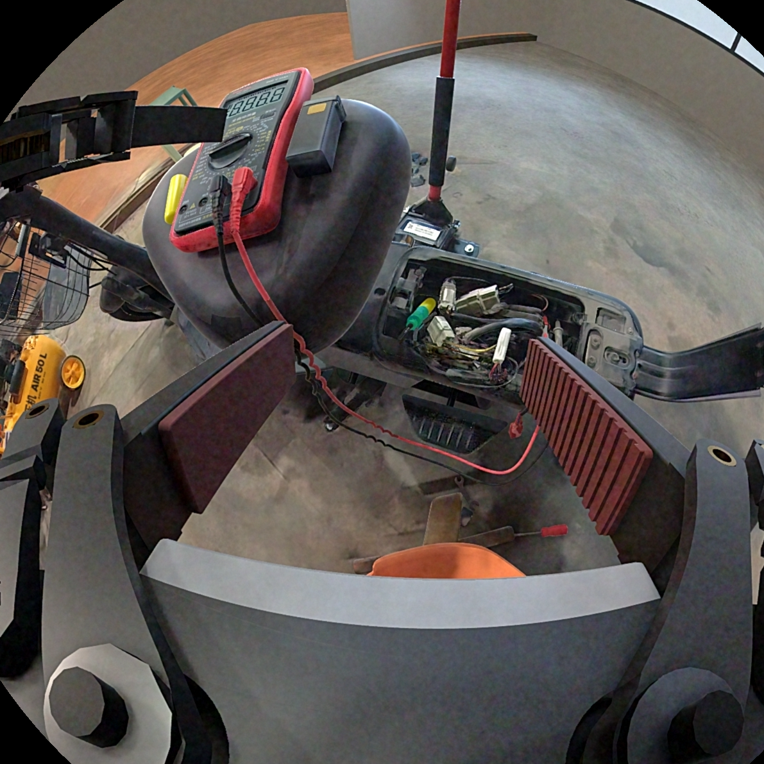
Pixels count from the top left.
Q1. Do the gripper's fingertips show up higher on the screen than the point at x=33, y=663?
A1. yes

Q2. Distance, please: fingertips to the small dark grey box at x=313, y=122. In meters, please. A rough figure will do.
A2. 0.19

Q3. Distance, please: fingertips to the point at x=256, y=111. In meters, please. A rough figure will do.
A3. 0.25

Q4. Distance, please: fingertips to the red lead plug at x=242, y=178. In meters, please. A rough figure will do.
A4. 0.16

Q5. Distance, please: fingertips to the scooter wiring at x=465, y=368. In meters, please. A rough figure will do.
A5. 0.26

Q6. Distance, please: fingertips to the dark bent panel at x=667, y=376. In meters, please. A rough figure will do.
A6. 0.36

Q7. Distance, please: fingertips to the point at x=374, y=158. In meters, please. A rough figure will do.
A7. 0.17

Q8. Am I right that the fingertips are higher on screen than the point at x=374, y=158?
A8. no

